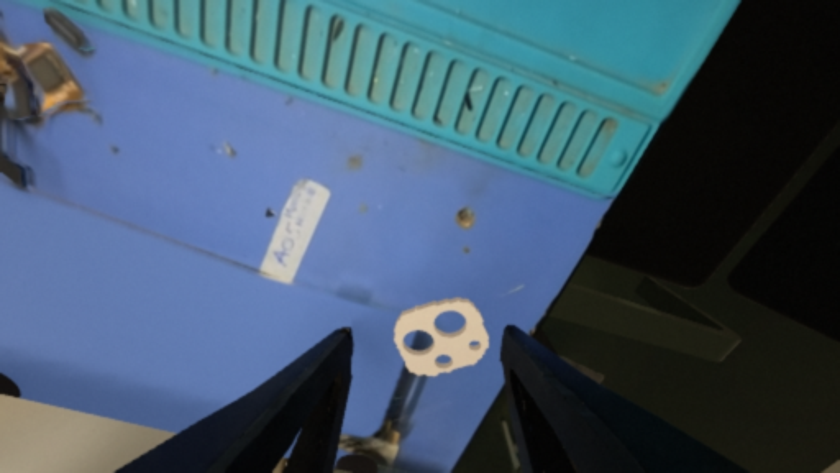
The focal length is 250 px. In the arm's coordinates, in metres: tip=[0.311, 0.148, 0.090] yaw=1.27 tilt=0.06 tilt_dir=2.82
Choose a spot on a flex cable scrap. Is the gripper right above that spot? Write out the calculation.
Flex cable scrap: at (66, 84)
Where the gripper would land: (425, 330)
Error right in the image ~ -0.099 m
Error up in the image ~ 0.086 m
Image right, in the arm's axes = (cos(yaw), sin(yaw)) = (cos(1.27), sin(1.27)) = (0.296, 0.955)
Image up, in the arm's axes = (-sin(yaw), cos(yaw)) = (-0.955, 0.296)
Move = error right * image right + error up * image up = -0.099 * (0.296, 0.955) + 0.086 * (-0.955, 0.296) = (-0.111, -0.069) m
Goal = tip + move = (0.311, 0.148) + (-0.111, -0.069) = (0.200, 0.079) m
Distance to move = sqrt((-0.111)**2 + (-0.069)**2) = 0.131 m
Lined up (within 0.02 m)? 0.131 >= 0.02, so no
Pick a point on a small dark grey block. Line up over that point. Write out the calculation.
Small dark grey block: at (68, 23)
Where the gripper would land: (425, 330)
Error right in the image ~ -0.090 m
Error up in the image ~ 0.099 m
Image right, in the arm's axes = (cos(yaw), sin(yaw)) = (cos(1.27), sin(1.27)) = (0.296, 0.955)
Image up, in the arm's axes = (-sin(yaw), cos(yaw)) = (-0.955, 0.296)
Move = error right * image right + error up * image up = -0.090 * (0.296, 0.955) + 0.099 * (-0.955, 0.296) = (-0.121, -0.057) m
Goal = tip + move = (0.311, 0.148) + (-0.121, -0.057) = (0.190, 0.091) m
Distance to move = sqrt((-0.121)**2 + (-0.057)**2) = 0.134 m
Lined up already (within 0.02 m)? 0.134 >= 0.02, so no
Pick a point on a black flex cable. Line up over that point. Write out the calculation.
Black flex cable: at (17, 96)
Where the gripper would land: (425, 330)
Error right in the image ~ -0.114 m
Error up in the image ~ 0.083 m
Image right, in the arm's axes = (cos(yaw), sin(yaw)) = (cos(1.27), sin(1.27)) = (0.296, 0.955)
Image up, in the arm's axes = (-sin(yaw), cos(yaw)) = (-0.955, 0.296)
Move = error right * image right + error up * image up = -0.114 * (0.296, 0.955) + 0.083 * (-0.955, 0.296) = (-0.113, -0.084) m
Goal = tip + move = (0.311, 0.148) + (-0.113, -0.084) = (0.198, 0.064) m
Distance to move = sqrt((-0.113)**2 + (-0.084)**2) = 0.141 m
Lined up already (within 0.02 m)? 0.141 >= 0.02, so no
